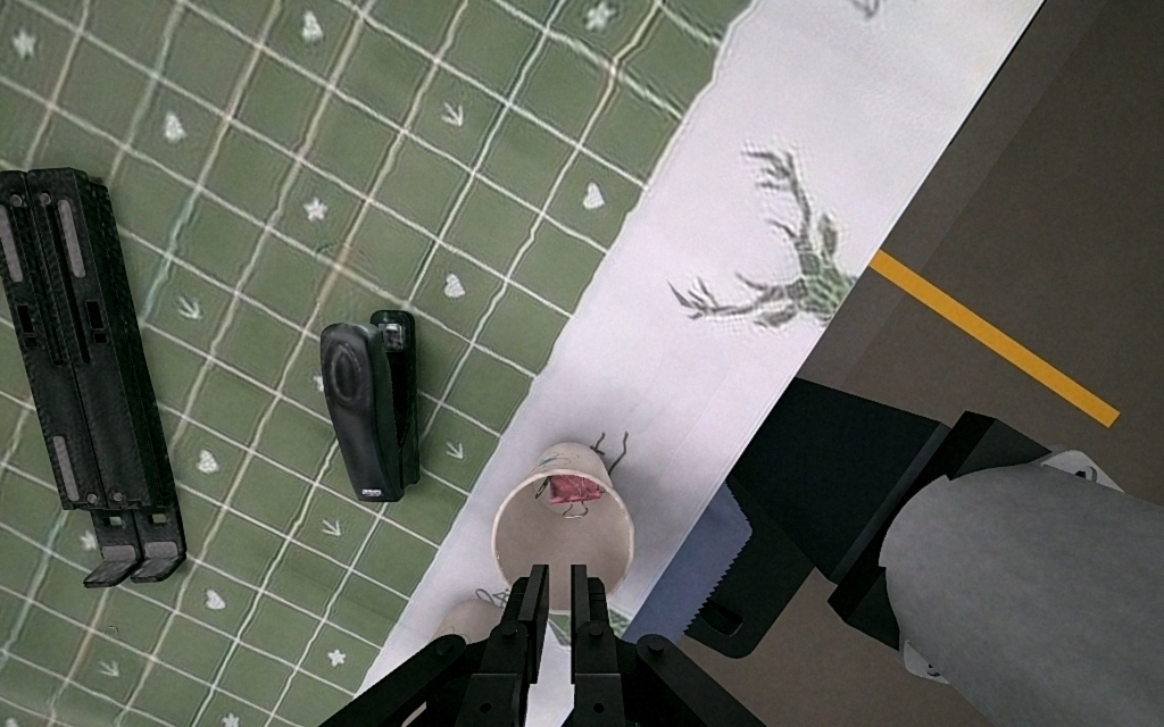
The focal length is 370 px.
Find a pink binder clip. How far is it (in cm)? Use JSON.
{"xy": [579, 489], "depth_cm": 24.7}
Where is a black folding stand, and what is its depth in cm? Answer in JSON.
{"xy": [83, 315], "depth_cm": 23.5}
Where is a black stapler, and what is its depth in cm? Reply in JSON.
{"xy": [373, 352], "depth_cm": 20.3}
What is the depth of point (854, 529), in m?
0.280
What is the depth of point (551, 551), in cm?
22.9
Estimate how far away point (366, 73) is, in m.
0.229
